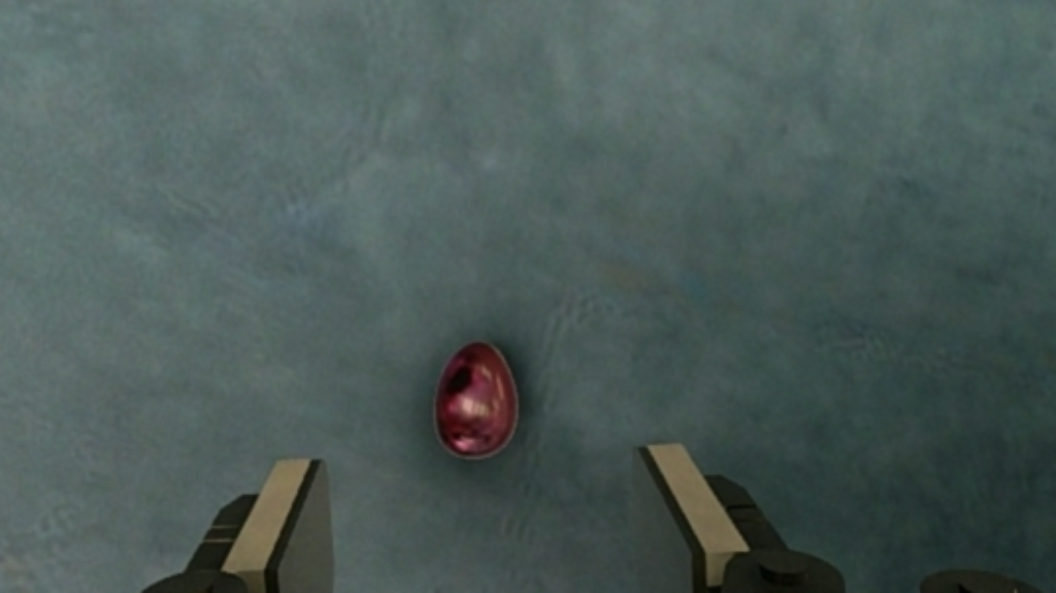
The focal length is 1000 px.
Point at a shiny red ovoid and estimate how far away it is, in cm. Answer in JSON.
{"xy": [473, 387], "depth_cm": 19.2}
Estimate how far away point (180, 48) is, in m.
0.200
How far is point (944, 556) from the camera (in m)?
0.212
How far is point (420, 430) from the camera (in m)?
0.210
